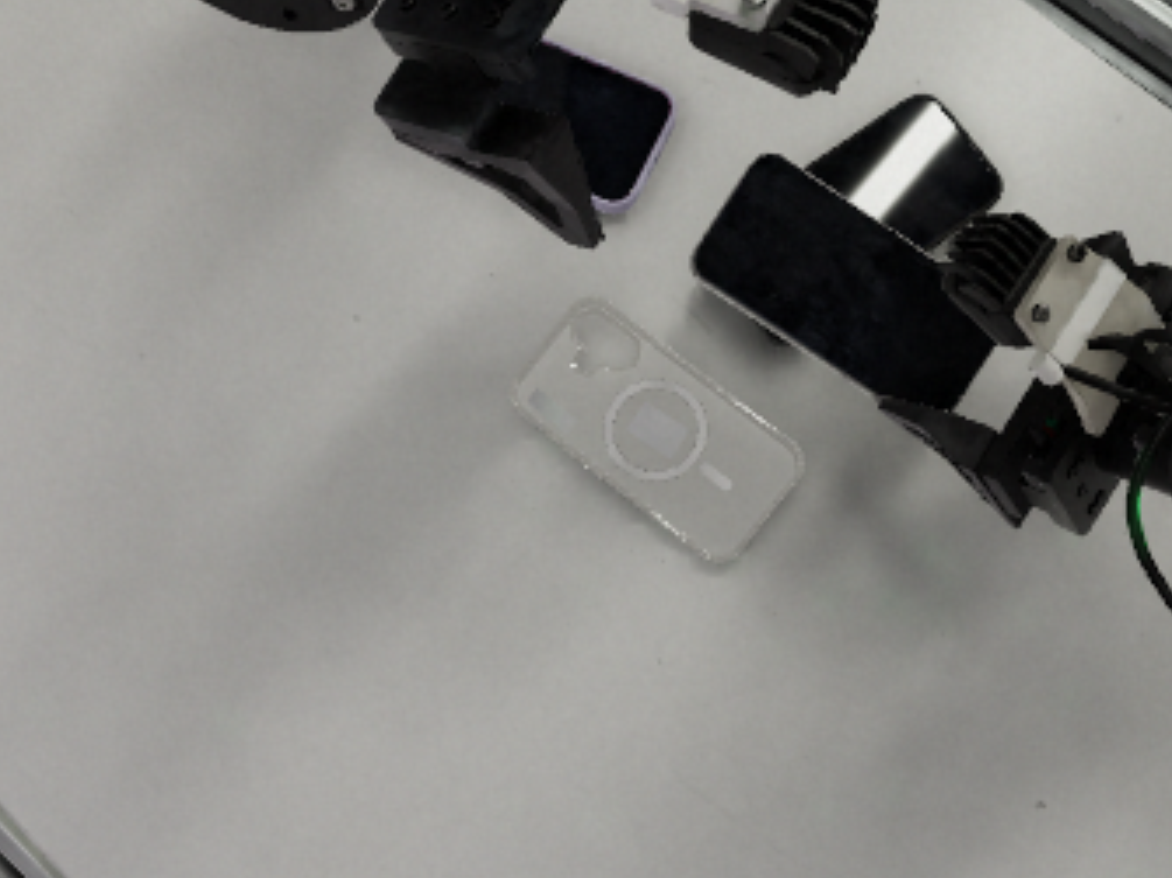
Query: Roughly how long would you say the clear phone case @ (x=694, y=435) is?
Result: 6.1 inches
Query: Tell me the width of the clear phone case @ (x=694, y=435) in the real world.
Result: 3.1 inches
